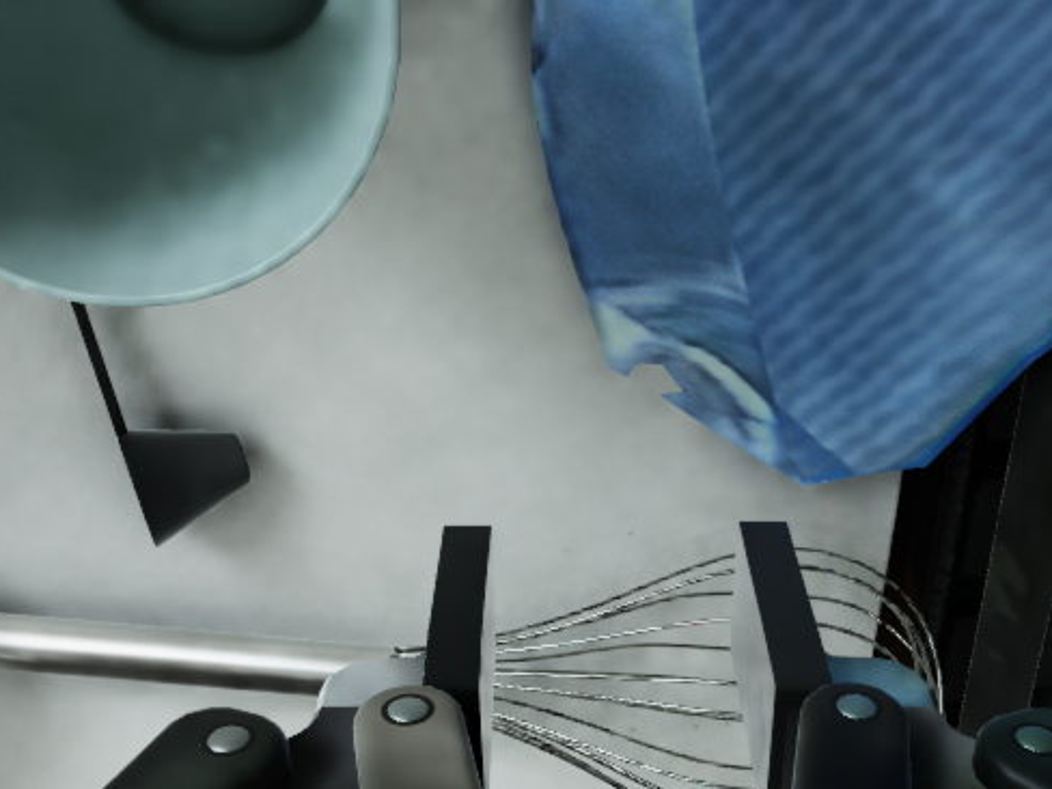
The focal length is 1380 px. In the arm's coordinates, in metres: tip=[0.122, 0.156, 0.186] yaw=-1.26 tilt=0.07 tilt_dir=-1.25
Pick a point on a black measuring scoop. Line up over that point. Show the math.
Black measuring scoop: pixel (201, 475)
Going straight down, the gripper lands at: (539, 221)
Gap right in the image ≈ -0.088 m
Gap up in the image ≈ -0.059 m
Image right, in the arm's axes = (cos(yaw), sin(yaw)) = (cos(-1.26), sin(-1.26)) = (0.306, -0.952)
Image up, in the arm's axes = (-sin(yaw), cos(yaw)) = (0.952, 0.306)
Move = gap right × image right + gap up × image up = -0.088 × (0.306, -0.952) + (-0.059) × (0.952, 0.306) = (-0.083, 0.066) m
New position = tip + move = (0.122, 0.156) + (-0.083, 0.066) = (0.039, 0.222) m
Distance to move = √((-0.083)² + 0.066²) = 0.106 m
Lined up before the move (within 0.02 m)? 0.106 ≥ 0.02, so no
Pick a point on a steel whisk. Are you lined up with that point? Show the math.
Steel whisk: pixel (121, 658)
Going straight down, the gripper lands at: (539, 221)
Gap right in the image ≈ -0.116 m
Gap up in the image ≈ -0.114 m
Image right, in the arm's axes = (cos(yaw), sin(yaw)) = (cos(-1.26), sin(-1.26)) = (0.306, -0.952)
Image up, in the arm's axes = (-sin(yaw), cos(yaw)) = (0.952, 0.306)
Move = gap right × image right + gap up × image up = -0.116 × (0.306, -0.952) + (-0.114) × (0.952, 0.306) = (-0.144, 0.076) m
New position = tip + move = (0.122, 0.156) + (-0.144, 0.076) = (-0.022, 0.232) m
Distance to move = √((-0.144)² + 0.076²) = 0.163 m
Lined up (within 0.02 m)? 0.163 ≥ 0.02, so no
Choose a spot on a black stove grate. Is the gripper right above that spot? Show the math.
Black stove grate: pixel (1018, 596)
Going straight down, the gripper lands at: (539, 221)
Gap right in the image ≈ 0.129 m
Gap up in the image ≈ -0.097 m
Image right, in the arm's axes = (cos(yaw), sin(yaw)) = (cos(-1.26), sin(-1.26)) = (0.306, -0.952)
Image up, in the arm's axes = (-sin(yaw), cos(yaw)) = (0.952, 0.306)
Move = gap right × image right + gap up × image up = 0.129 × (0.306, -0.952) + (-0.097) × (0.952, 0.306) = (-0.053, -0.152) m
New position = tip + move = (0.122, 0.156) + (-0.053, -0.152) = (0.069, 0.004) m
Distance to move = √((-0.053)² + (-0.152)²) = 0.161 m
Lined up (within 0.02 m)? 0.161 ≥ 0.02, so no
